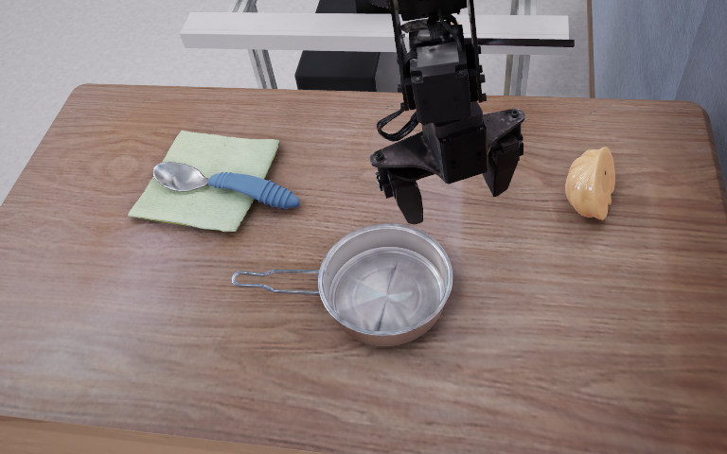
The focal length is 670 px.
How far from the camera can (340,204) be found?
1.914 feet

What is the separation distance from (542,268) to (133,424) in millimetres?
322

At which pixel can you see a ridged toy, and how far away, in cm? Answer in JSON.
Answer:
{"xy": [586, 171], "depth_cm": 51.9}

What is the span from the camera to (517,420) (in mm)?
449

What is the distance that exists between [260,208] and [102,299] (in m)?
0.149

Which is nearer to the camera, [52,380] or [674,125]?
[52,380]

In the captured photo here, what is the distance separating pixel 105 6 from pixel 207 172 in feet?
5.351

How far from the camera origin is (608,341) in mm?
478

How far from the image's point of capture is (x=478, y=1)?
182.4 cm

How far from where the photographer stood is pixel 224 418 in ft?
1.544

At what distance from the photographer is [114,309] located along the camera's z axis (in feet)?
1.764

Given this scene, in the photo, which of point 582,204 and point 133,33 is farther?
point 133,33

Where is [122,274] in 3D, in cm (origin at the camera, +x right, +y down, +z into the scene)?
(-20.0, 4.0, 55.9)

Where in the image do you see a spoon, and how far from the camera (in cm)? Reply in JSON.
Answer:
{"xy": [272, 195], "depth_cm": 57.5}

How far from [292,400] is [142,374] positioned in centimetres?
11.7

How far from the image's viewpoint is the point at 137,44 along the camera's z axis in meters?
1.855

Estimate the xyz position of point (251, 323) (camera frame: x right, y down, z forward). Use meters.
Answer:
(-0.086, 0.074, 0.517)

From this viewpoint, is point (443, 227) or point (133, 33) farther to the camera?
point (133, 33)

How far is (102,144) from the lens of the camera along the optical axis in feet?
2.175

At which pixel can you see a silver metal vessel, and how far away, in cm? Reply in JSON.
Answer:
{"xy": [397, 275], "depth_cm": 53.0}
